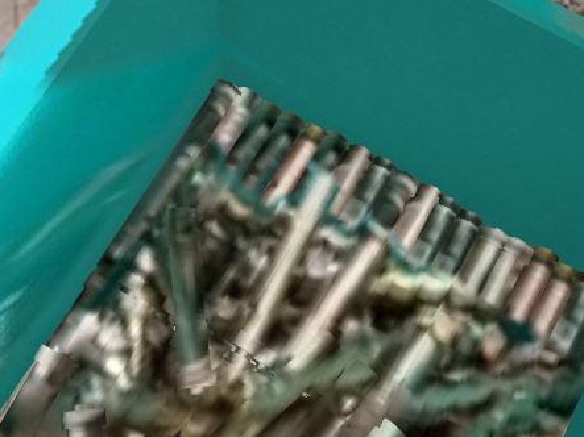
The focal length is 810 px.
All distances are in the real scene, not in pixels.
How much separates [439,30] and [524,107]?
25mm

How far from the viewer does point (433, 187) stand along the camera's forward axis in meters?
0.226

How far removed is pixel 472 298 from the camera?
218mm

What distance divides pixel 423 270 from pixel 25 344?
10.5 centimetres

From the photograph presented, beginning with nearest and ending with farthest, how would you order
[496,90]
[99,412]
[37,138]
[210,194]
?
[37,138] < [496,90] < [99,412] < [210,194]

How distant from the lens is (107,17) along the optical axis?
14.8 centimetres

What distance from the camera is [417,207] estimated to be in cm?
22.4

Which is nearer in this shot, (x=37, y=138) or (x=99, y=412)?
(x=37, y=138)

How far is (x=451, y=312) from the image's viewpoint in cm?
21.7

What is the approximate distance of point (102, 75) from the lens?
0.159m

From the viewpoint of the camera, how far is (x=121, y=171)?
0.646 feet

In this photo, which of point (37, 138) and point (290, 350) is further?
point (290, 350)

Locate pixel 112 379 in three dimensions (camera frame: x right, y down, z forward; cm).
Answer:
(-4.6, 4.1, 20.6)

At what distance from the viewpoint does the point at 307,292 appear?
21.5 centimetres

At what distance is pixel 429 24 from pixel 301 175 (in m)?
0.070

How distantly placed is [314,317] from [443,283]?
0.036m

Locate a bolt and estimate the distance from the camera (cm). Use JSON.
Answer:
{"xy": [85, 424], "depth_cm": 19.1}

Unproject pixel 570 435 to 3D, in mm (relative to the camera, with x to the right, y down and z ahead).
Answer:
(70, 55, 211)
